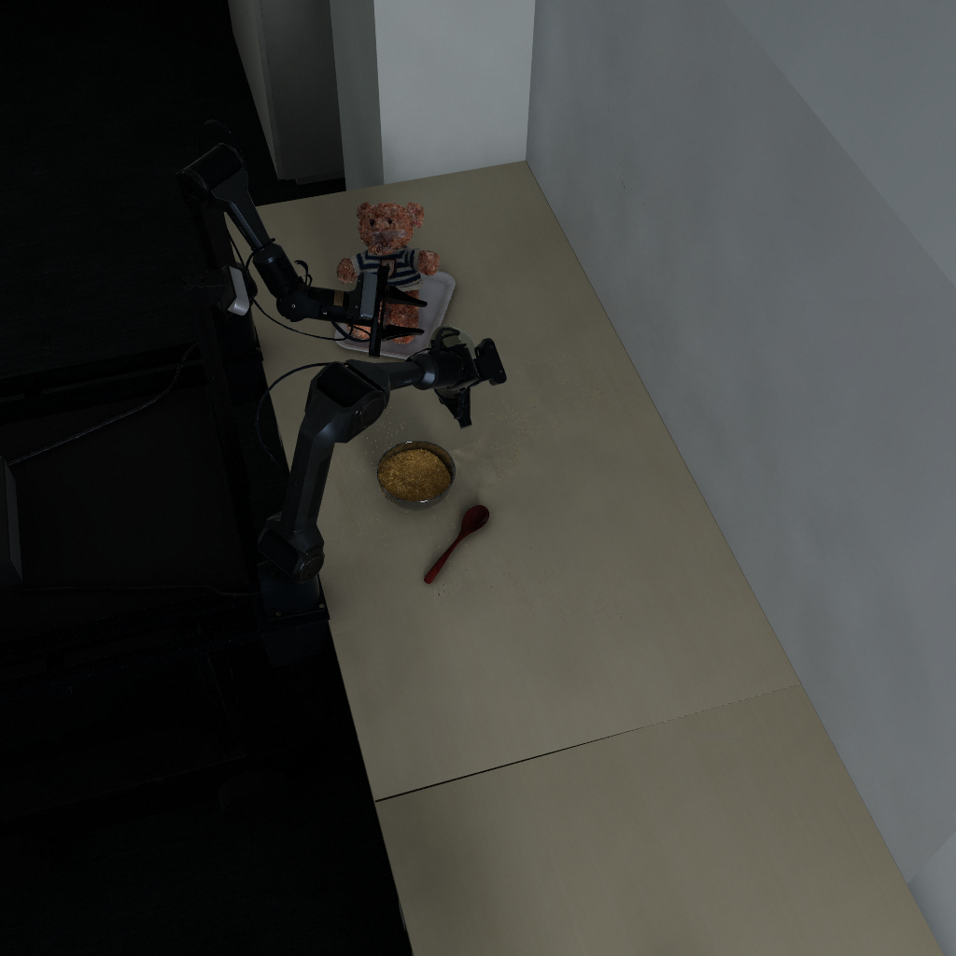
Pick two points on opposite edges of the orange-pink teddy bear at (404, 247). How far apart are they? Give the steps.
True size ≈ 16.6 cm
Endpoints: (361, 239), (439, 255)
Apparent size = √((439 - 361)² + (255 - 239)²) = 80 px
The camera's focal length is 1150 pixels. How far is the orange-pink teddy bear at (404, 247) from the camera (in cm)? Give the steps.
Depth = focal length × true size / apparent size = 1150 × 16.6 / 80 = 238.6 cm
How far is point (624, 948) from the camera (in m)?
1.587
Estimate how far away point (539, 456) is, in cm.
212.3
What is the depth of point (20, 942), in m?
2.296
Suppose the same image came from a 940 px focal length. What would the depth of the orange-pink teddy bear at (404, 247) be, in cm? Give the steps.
Depth = focal length × true size / apparent size = 940 × 16.6 / 80 = 195.1 cm
